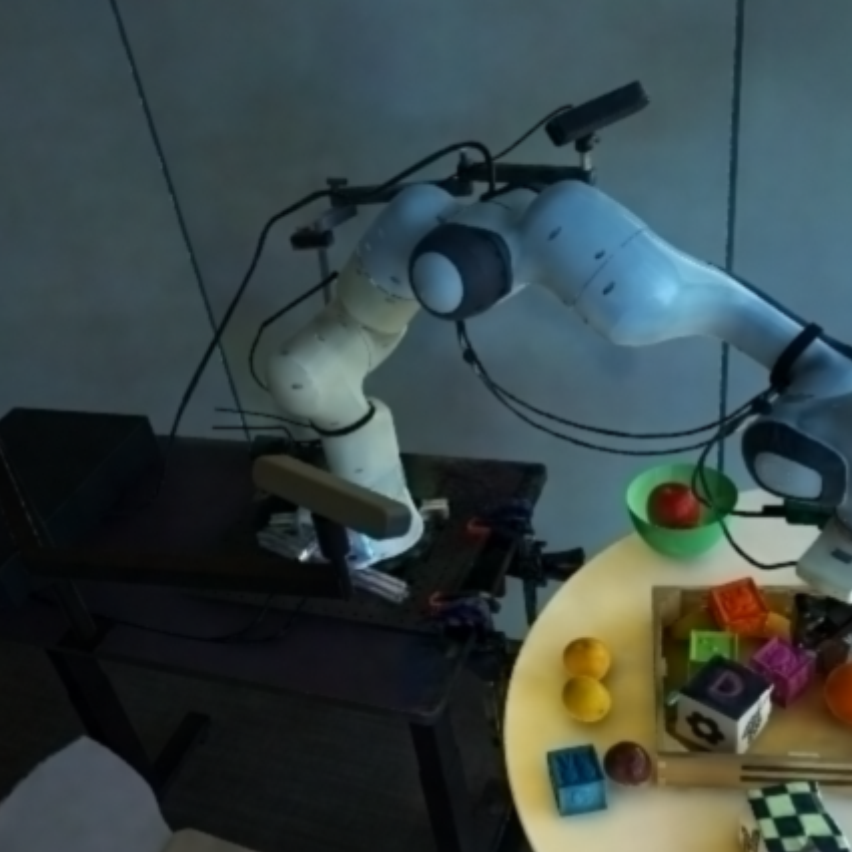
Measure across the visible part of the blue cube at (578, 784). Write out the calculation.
Actual size ≈ 7.6 cm
Edges: (571, 747), (584, 813)
Apparent size = √((584 − 571)² + (813 − 747)²) = 67 px
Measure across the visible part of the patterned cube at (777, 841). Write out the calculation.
Actual size ≈ 10.4 cm
Edges: (743, 848), (839, 829)
Apparent size = √((839 − 743)² + (848 − 829)²) = 98 px
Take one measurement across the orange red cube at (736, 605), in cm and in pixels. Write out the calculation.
Actual size ≈ 7.6 cm
Edges: (730, 581), (746, 637)
Apparent size = √((746 − 730)² + (637 − 581)²) = 58 px
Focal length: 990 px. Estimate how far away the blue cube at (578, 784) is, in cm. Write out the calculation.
Distance = focal length × actual size ÷ apparent size = 990 × 7.6 ÷ 67 = 112.3 cm
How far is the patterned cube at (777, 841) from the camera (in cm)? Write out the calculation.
Distance = focal length × actual size ÷ apparent size = 990 × 10.4 ÷ 98 = 105.1 cm
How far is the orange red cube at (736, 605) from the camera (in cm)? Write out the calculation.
Distance = focal length × actual size ÷ apparent size = 990 × 7.6 ÷ 58 = 129.7 cm
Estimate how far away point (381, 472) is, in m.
1.469
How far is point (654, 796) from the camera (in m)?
1.142
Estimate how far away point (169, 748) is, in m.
2.651
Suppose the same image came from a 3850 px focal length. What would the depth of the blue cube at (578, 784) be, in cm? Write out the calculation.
Distance = focal length × actual size ÷ apparent size = 3850 × 7.6 ÷ 67 = 436.7 cm
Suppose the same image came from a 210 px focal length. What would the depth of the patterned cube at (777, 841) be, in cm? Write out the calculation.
Distance = focal length × actual size ÷ apparent size = 210 × 10.4 ÷ 98 = 22.3 cm
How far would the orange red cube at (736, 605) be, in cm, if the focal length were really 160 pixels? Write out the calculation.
Distance = focal length × actual size ÷ apparent size = 160 × 7.6 ÷ 58 = 21.0 cm
